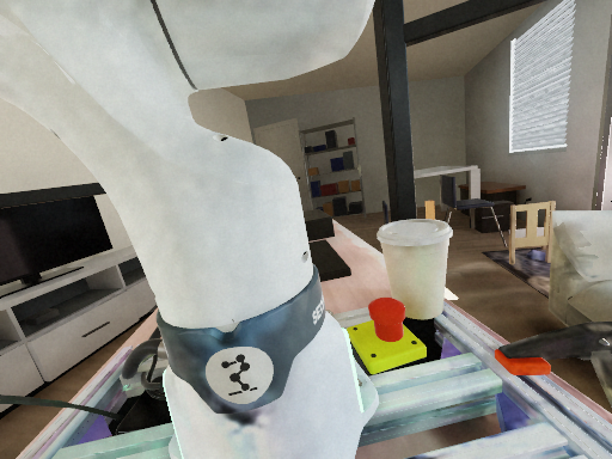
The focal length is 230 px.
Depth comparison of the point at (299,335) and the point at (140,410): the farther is the point at (140,410).
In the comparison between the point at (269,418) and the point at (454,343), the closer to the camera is the point at (269,418).
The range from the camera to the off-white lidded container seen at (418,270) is 28.2 cm.
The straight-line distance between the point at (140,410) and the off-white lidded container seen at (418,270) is 35.8 cm.
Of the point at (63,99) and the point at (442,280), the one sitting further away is the point at (442,280).
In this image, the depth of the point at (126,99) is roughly 10.2 cm.
